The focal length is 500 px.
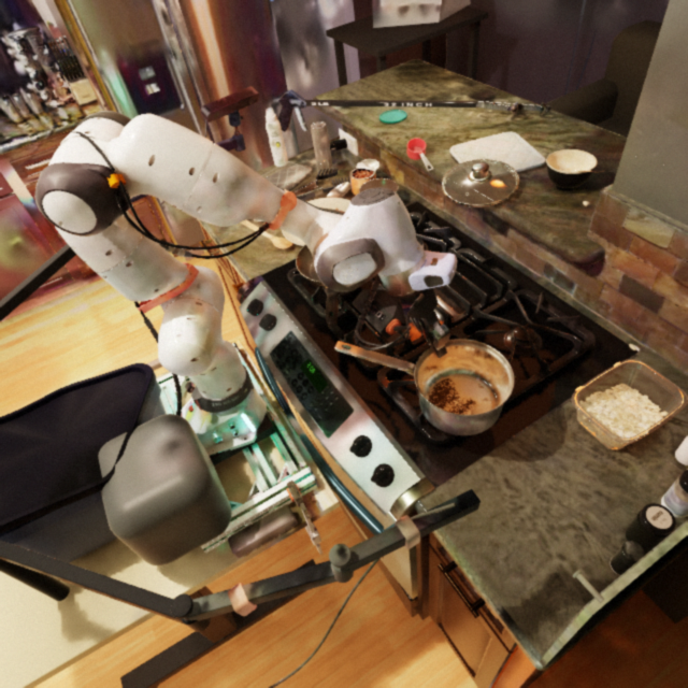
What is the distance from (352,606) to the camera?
1.670m

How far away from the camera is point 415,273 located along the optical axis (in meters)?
0.831

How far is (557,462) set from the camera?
0.953 metres

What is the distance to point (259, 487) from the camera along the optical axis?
111.6cm

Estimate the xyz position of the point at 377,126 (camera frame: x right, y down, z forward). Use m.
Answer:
(0.109, -0.700, 1.609)

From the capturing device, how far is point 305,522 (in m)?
1.096

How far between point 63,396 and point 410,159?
3.613 ft

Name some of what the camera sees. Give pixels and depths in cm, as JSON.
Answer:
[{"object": "steel saucepan", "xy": [483, 389], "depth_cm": 99.8}]

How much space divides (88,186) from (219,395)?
1.747 ft

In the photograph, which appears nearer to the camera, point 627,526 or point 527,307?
point 627,526

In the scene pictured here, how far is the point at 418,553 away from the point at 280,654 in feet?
2.504

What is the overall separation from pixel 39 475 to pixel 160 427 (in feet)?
0.786

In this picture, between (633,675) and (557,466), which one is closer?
(557,466)

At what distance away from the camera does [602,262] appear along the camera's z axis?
110.5 centimetres

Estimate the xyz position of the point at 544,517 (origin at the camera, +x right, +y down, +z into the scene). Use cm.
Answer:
(35.6, 30.8, 88.8)

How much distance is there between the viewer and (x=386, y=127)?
1.596 meters

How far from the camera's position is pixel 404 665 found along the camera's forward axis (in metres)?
1.540
